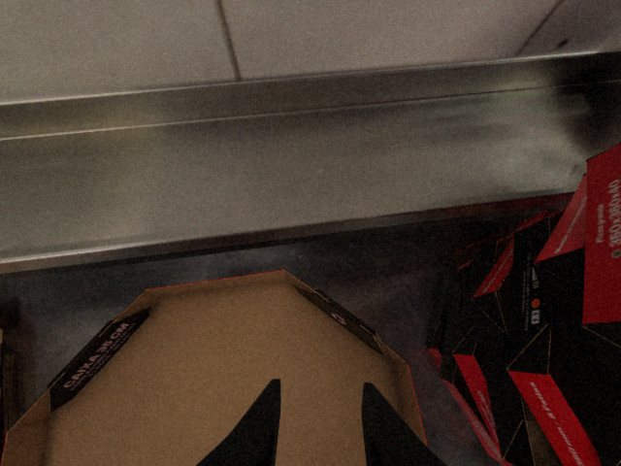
Input: Judging by depth only, is point (570,158) nearer to the viewer than point (309,434)? (yes/no)
Output: no
Input: Which is at a greater distance from the camera, point (456,430) or point (574,226)?
Output: point (456,430)
Input: how far away is point (574,226) from point (456,430)
Use cm. Digits only.
Output: 32.9
Input: Camera-to-point (211,308) range? Use cm. Digits only.
Output: 31.0
Input: Distance from point (570,158) to point (211,308)? Use cm. Digits only.
Output: 47.1
